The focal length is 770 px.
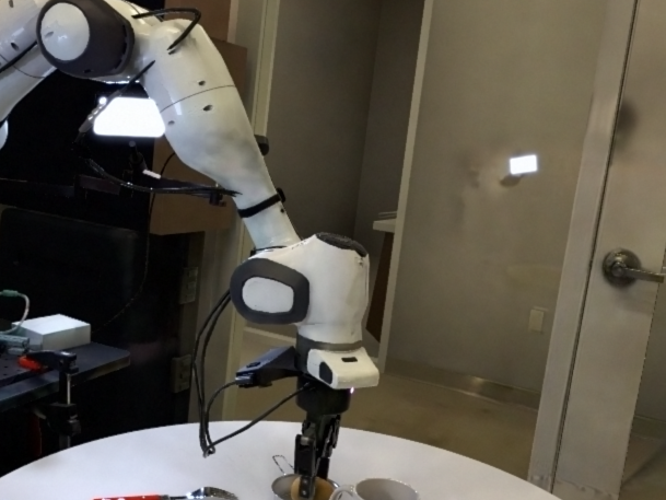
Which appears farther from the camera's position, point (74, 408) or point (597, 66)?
point (597, 66)

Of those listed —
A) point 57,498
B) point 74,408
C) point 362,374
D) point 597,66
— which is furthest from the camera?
point 597,66

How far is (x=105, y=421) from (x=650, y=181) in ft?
5.254

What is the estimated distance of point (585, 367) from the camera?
2002 millimetres

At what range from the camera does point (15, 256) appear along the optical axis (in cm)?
227.6

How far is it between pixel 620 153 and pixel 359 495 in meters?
1.319

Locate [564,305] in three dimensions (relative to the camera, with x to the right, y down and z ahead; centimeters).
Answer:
(61.4, 14.8, 201.2)

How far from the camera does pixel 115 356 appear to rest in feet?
4.437

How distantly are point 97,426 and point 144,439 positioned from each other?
1.049m

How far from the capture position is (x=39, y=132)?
2.213 m

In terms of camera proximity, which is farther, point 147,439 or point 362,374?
point 147,439

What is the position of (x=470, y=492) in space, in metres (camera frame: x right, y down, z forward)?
(0.211, 0.372, 1.164)

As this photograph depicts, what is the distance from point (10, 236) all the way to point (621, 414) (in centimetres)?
178.4

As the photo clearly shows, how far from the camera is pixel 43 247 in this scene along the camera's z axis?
7.283 feet

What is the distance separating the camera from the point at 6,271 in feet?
7.515

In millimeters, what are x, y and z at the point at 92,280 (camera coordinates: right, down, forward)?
(-673, 86, 2166)

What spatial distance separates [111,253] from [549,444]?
1.304 metres

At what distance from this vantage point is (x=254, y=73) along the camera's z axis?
235.5 centimetres

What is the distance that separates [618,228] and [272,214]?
117.6 centimetres

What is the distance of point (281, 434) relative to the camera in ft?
4.280

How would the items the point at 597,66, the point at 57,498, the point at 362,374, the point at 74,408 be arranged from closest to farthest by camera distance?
1. the point at 362,374
2. the point at 57,498
3. the point at 74,408
4. the point at 597,66

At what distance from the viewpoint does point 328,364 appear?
3.129ft

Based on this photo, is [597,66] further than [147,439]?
Yes
